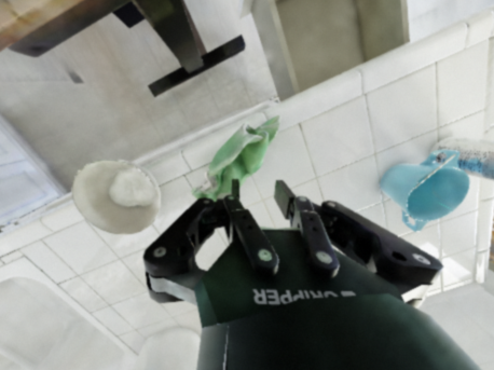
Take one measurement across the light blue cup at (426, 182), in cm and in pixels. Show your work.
Real size: about 9.6 cm
Edge pixels: (416, 164), (446, 214)
Size in the image = sqrt((446 - 416)^2 + (214 - 164)^2) = 58 px
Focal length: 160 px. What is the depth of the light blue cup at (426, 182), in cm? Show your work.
Depth = focal length * real size / size in the image = 160 * 9.6 / 58 = 26.5 cm
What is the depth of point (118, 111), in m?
1.11
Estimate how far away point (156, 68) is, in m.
1.03
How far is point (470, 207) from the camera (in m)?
0.35
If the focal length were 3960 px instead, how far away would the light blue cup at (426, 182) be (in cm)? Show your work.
Depth = focal length * real size / size in the image = 3960 * 9.6 / 58 = 655.4 cm
